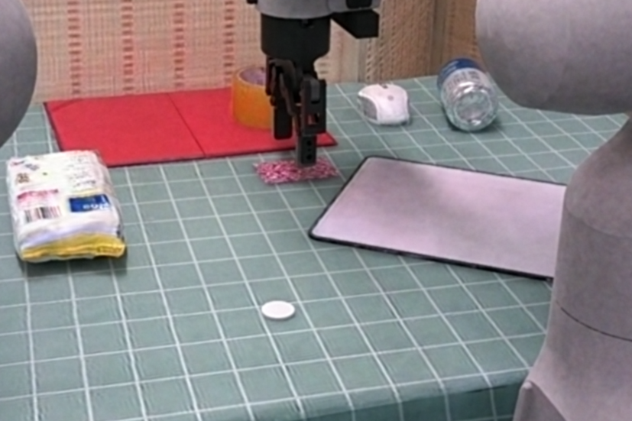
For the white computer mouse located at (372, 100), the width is 0.07 m.
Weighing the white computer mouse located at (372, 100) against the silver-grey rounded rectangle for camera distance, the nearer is the silver-grey rounded rectangle.
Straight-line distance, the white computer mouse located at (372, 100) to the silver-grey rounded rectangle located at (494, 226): 0.33 m.
